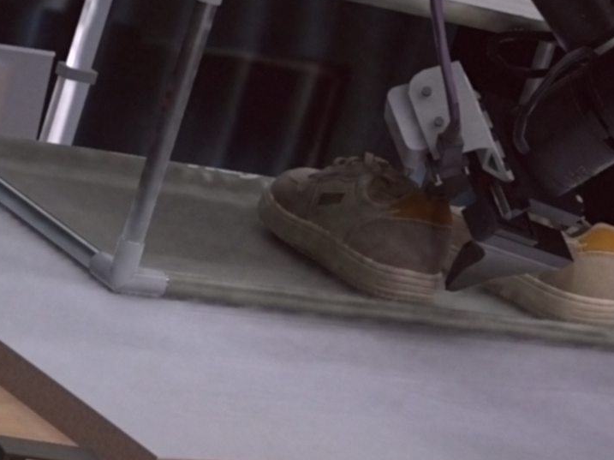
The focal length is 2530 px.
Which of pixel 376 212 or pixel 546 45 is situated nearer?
pixel 376 212

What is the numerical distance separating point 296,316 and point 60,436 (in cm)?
29.4

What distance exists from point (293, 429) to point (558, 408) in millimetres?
247

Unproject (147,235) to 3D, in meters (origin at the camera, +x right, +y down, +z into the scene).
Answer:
(-0.096, 0.003, 1.526)

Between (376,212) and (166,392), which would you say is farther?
(376,212)

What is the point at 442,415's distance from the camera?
1.344m

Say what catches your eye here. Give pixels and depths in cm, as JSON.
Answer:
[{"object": "sneaker", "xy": [405, 255], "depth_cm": 153.5}]

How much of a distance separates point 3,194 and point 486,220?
0.284 meters

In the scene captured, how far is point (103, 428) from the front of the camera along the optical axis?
116.5 centimetres

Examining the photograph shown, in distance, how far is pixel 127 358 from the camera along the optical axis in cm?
126.6

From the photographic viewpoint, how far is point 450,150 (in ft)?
4.541

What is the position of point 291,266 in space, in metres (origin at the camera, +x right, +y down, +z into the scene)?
(-0.010, 0.023, 1.561)

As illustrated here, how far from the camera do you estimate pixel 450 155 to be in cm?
139.0

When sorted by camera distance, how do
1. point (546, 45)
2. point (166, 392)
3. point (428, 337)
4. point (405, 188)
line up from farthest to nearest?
point (546, 45) → point (405, 188) → point (428, 337) → point (166, 392)

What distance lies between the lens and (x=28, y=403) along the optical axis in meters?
1.209

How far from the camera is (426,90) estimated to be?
140.7 cm

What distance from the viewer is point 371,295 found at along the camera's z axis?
154.2 cm

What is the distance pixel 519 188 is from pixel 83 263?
0.820ft
